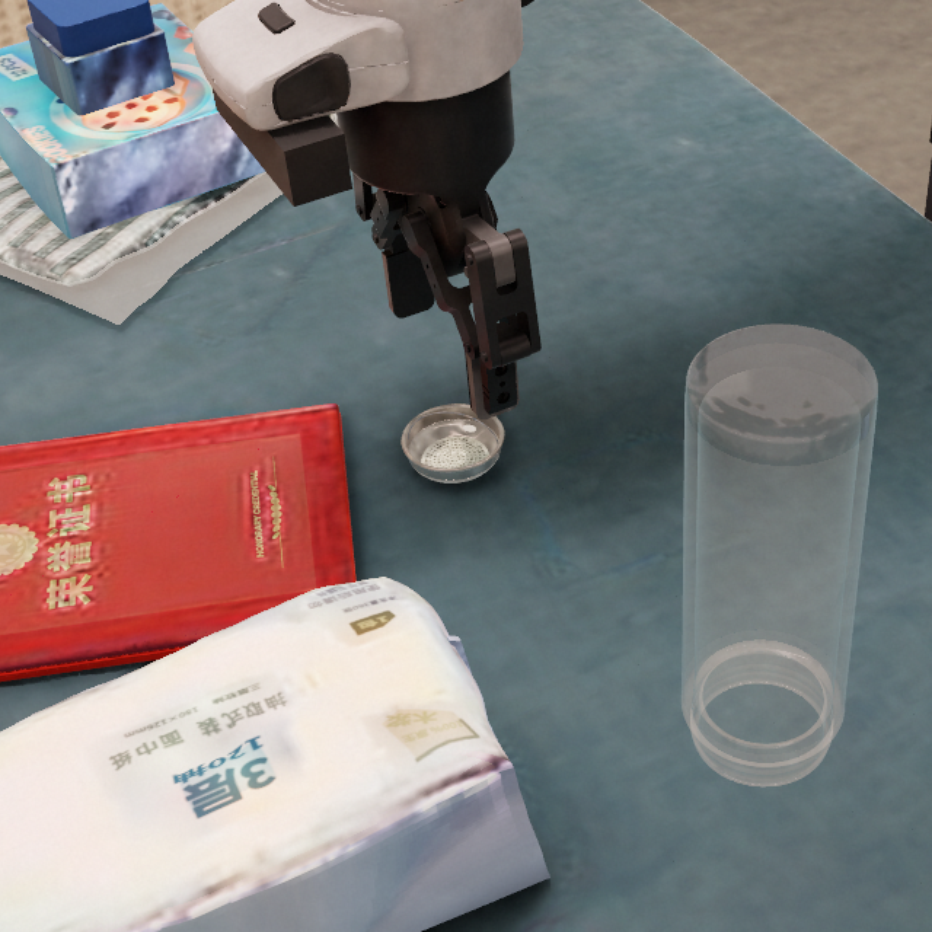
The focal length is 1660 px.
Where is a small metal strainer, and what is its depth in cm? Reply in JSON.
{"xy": [478, 444], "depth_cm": 84.7}
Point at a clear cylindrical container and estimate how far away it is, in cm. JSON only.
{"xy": [753, 532], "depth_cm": 58.1}
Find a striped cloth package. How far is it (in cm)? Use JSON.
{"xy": [9, 232], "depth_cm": 97.7}
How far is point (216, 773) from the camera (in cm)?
57.5
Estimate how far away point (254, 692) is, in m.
0.603
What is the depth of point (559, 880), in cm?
65.2
